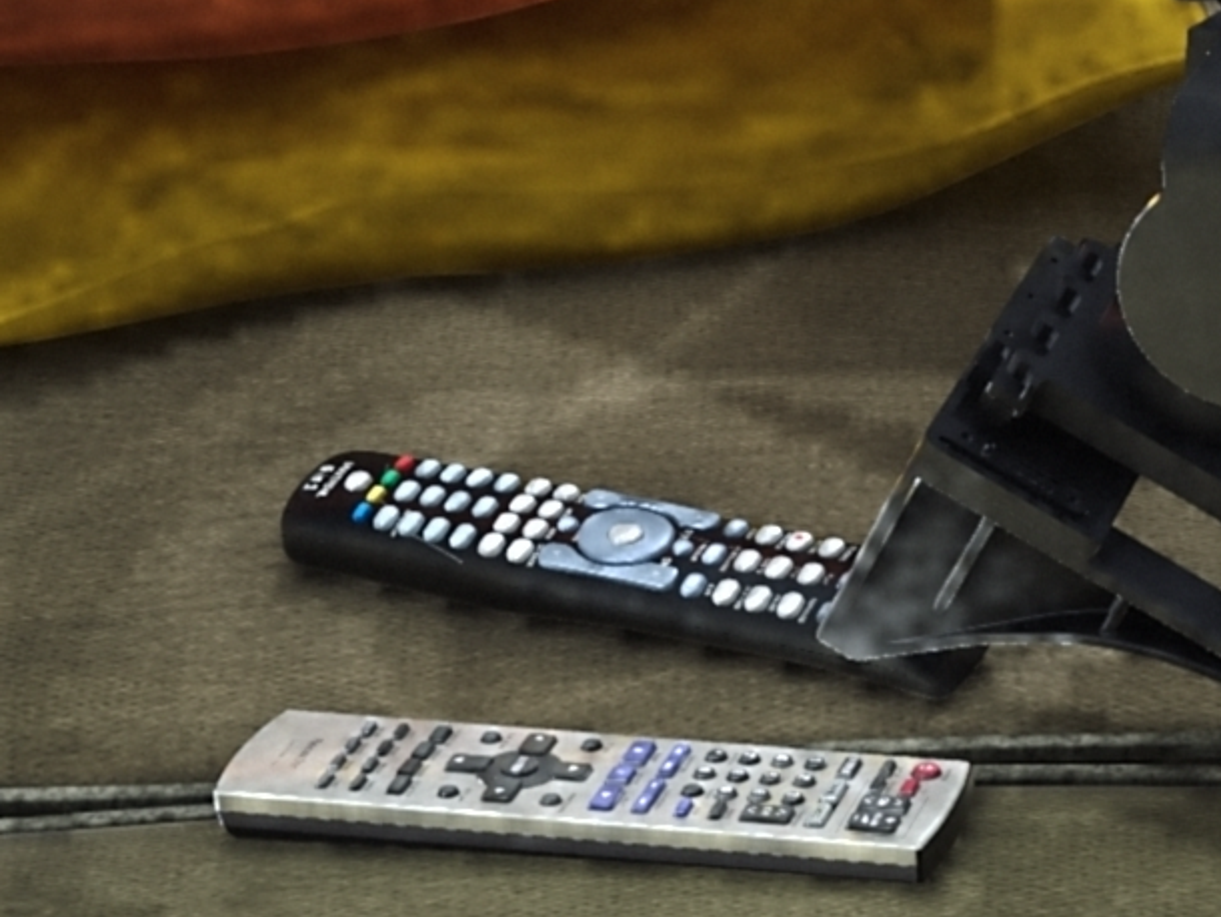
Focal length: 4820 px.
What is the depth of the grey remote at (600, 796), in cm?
126.7
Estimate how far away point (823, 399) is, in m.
1.410
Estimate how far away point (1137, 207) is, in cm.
151.7
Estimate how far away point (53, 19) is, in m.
1.388
